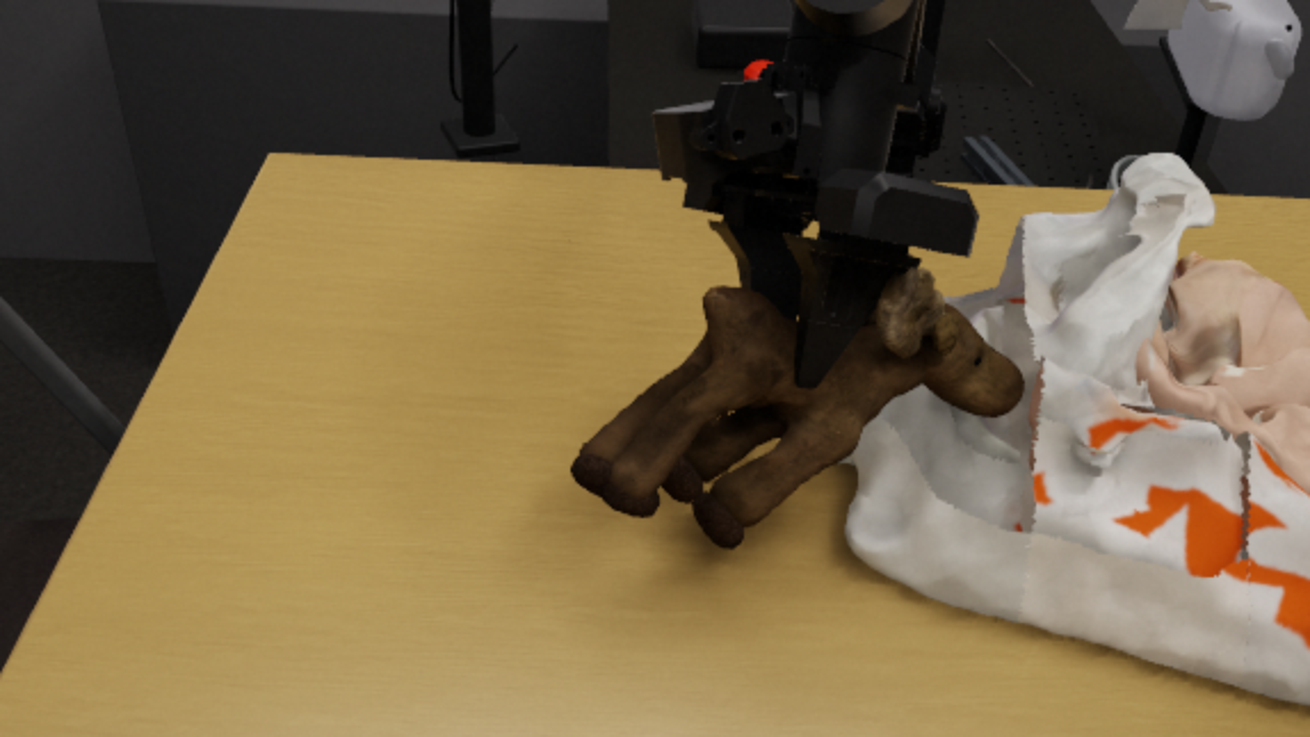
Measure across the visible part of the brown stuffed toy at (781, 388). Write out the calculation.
Actual size ≈ 19.8 cm
Opposite edges: (582, 488), (949, 305)
Size in pixels = √((949 − 582)² + (488 − 305)²) = 410 px
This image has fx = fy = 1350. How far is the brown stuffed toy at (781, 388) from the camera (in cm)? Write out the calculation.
Distance from the camera = focal length × actual size / size in pixels = 1350 × 19.8 / 410 = 65.2 cm
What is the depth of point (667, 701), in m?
0.601
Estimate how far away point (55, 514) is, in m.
2.192
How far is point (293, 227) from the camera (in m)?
0.914
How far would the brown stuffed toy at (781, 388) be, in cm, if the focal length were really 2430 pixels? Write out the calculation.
Distance from the camera = focal length × actual size / size in pixels = 2430 × 19.8 / 410 = 117.4 cm
